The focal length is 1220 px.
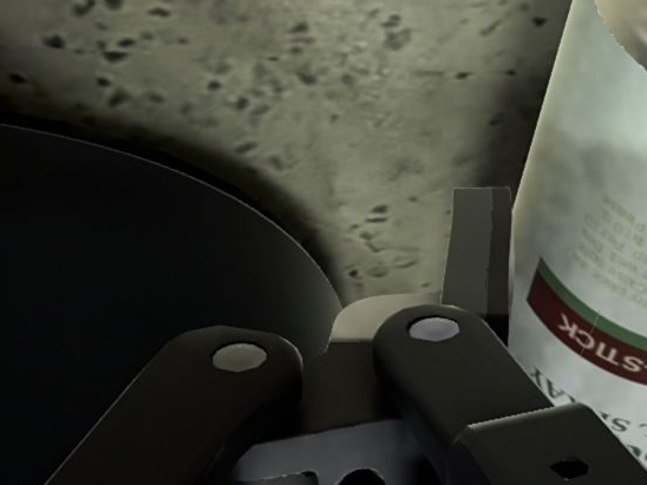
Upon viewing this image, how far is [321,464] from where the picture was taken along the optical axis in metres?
0.117

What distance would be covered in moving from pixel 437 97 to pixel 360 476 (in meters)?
0.097

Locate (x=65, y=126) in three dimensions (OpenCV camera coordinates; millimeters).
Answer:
(-42, -19, 202)

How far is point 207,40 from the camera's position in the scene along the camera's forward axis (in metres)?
0.194

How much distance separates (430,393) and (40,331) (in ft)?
0.264

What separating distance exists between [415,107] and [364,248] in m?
0.040

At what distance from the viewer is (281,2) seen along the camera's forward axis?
189mm

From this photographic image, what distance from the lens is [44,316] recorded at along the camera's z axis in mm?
174

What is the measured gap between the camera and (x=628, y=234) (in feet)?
0.548

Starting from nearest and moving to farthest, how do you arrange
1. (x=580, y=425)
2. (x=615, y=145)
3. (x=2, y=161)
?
1. (x=580, y=425)
2. (x=615, y=145)
3. (x=2, y=161)

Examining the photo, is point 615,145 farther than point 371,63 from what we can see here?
No

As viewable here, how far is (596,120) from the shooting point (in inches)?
6.34

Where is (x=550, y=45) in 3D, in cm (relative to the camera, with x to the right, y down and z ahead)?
(3.8, -3.3, 20.1)

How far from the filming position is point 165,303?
186mm

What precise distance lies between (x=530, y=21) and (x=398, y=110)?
2.8cm

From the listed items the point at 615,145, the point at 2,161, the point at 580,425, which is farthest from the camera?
the point at 2,161

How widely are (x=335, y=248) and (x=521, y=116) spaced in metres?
0.048

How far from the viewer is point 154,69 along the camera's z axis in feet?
0.650

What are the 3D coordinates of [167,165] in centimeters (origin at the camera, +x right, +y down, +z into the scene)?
(-2.7, -1.3, 21.1)

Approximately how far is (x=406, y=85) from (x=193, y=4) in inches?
1.55

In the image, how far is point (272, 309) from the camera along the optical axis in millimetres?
204

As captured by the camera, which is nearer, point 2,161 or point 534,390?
point 534,390

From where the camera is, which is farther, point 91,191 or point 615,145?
point 91,191
